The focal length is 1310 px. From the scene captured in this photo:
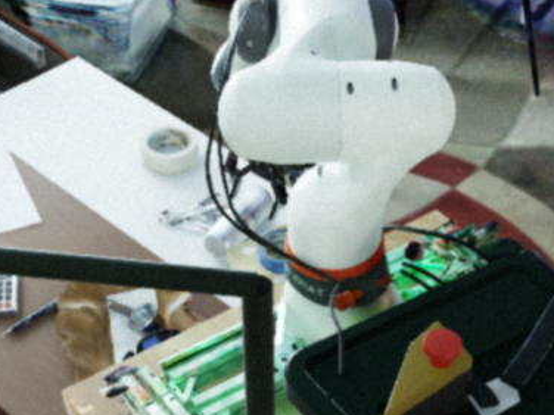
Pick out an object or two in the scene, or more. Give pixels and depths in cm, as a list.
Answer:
- white tape roll (151, 159): 244.1 cm
- black curved strip (545, 323): 140.2 cm

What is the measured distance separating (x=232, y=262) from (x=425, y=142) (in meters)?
0.886

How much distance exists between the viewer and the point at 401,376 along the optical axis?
50.87 inches

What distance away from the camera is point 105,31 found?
10.737 feet

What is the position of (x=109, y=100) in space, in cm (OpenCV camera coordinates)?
(-33.2, -21.2, 264.4)

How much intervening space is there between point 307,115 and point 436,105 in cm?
13.8

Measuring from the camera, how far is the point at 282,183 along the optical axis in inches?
89.90

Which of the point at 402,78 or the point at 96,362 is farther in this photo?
the point at 96,362

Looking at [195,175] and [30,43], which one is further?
[30,43]

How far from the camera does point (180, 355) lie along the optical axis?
1.616m

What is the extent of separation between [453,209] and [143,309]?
109.4cm

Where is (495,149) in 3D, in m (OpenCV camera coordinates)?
(0.531, -0.142, 3.175)

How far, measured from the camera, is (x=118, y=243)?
2.307m

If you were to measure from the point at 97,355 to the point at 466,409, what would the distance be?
2.854ft

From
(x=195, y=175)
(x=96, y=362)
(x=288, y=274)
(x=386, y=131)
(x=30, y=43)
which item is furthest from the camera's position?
(x=30, y=43)

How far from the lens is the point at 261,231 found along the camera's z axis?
232.9 centimetres

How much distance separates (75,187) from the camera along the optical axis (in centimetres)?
242.9

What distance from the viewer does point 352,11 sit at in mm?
1510
